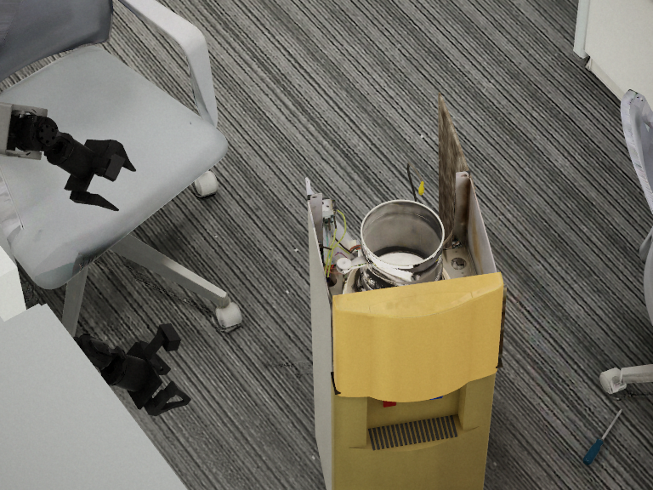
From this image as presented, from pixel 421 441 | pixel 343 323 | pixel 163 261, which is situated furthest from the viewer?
pixel 163 261

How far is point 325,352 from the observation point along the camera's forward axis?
417.1cm

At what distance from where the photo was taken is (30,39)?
4.701 meters

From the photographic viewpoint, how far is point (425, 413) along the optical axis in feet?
13.993

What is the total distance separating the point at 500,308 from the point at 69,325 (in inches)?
48.42

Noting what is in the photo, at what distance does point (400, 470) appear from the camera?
14.102 feet

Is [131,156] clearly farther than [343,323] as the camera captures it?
Yes

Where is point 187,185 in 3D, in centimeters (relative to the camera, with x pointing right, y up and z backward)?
(-29.5, 12.7, -460.0)

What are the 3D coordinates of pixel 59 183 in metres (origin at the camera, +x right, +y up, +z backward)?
(-0.563, 0.130, -4.587)

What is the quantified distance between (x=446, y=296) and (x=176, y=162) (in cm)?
92.5

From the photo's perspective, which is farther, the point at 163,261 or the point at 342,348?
the point at 163,261

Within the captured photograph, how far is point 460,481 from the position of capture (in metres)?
4.416

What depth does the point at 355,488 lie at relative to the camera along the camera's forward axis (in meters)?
4.372

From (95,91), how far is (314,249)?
88.7 cm

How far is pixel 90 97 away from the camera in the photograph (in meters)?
4.723

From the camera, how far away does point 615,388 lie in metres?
4.777

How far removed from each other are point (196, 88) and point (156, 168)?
7.78 inches

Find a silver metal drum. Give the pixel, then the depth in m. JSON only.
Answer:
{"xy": [379, 267], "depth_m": 3.975}

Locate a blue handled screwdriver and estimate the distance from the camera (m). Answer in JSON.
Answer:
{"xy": [596, 447], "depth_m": 4.714}
